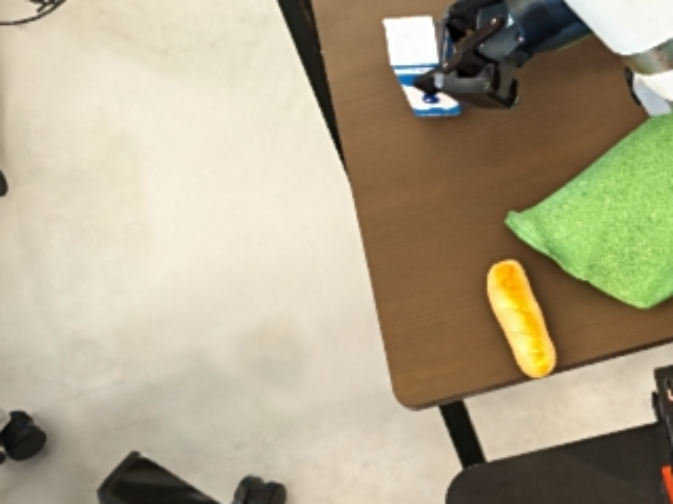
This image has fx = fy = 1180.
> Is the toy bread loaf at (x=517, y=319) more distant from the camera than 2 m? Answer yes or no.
No.
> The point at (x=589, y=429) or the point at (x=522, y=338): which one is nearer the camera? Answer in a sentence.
Between the point at (x=589, y=429) and the point at (x=522, y=338), the lens is nearest to the point at (x=522, y=338).
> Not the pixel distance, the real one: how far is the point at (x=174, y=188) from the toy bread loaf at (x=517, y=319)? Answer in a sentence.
A straight line from the point at (x=174, y=188) to the toy bread loaf at (x=517, y=319) would be 1.09 m long.
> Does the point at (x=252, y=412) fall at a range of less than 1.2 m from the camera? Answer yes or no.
No.
